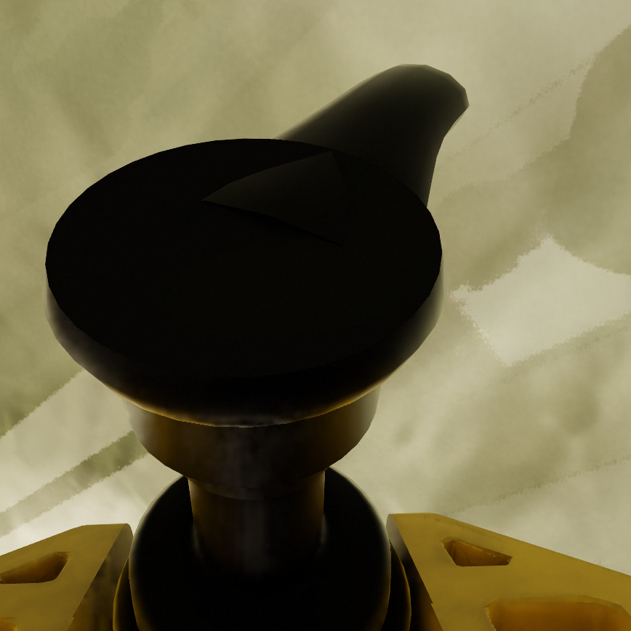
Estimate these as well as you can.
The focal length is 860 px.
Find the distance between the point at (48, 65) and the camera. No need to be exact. Its depth is about 11 inches.
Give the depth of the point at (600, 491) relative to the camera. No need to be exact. Looks like 10 inches.
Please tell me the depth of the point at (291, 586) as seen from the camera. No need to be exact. Roughly 3 inches from the viewpoint.
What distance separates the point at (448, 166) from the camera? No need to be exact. Depth: 9 inches.
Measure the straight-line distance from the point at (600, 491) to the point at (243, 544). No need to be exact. About 8 inches.
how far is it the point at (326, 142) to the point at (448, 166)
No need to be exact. Estimated: 7 inches.
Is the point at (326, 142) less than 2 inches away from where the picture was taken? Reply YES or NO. NO.
